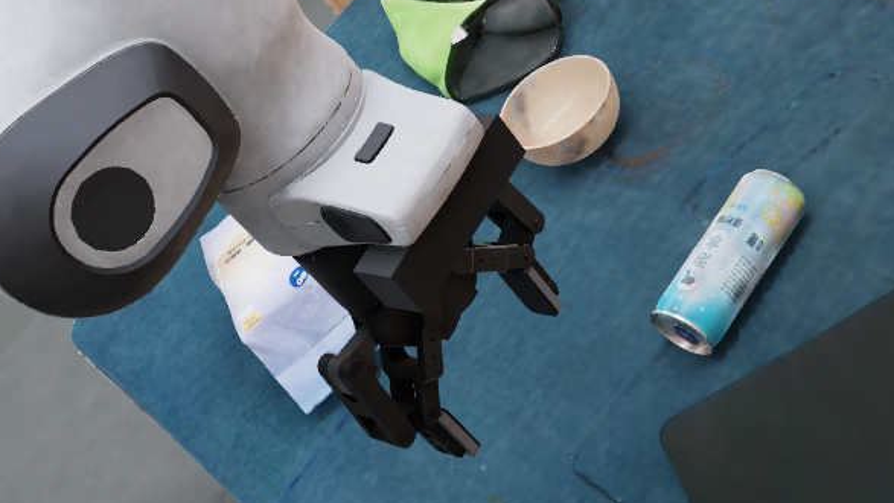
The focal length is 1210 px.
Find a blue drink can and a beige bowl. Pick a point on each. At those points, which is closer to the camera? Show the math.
Blue drink can: at (748, 229), depth ≈ 93.2 cm
Beige bowl: at (567, 113), depth ≈ 120.6 cm
Depths: 93.2 < 120.6
Answer: blue drink can
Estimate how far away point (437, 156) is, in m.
0.492
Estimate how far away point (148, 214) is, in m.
0.456
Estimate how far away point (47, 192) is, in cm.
43.3
